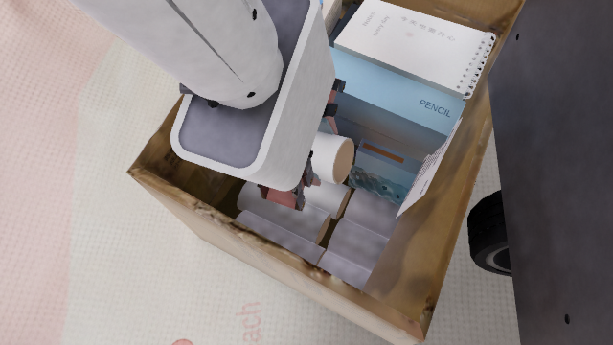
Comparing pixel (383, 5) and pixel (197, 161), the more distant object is pixel (383, 5).
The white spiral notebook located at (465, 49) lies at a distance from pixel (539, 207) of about 23 cm.
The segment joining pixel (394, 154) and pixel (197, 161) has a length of 30 cm.
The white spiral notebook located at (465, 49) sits 40 cm from the camera.
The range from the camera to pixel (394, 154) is 44 cm.
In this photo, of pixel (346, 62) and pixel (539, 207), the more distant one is pixel (346, 62).
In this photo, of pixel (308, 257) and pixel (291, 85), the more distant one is pixel (308, 257).
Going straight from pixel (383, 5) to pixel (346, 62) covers 8 cm.
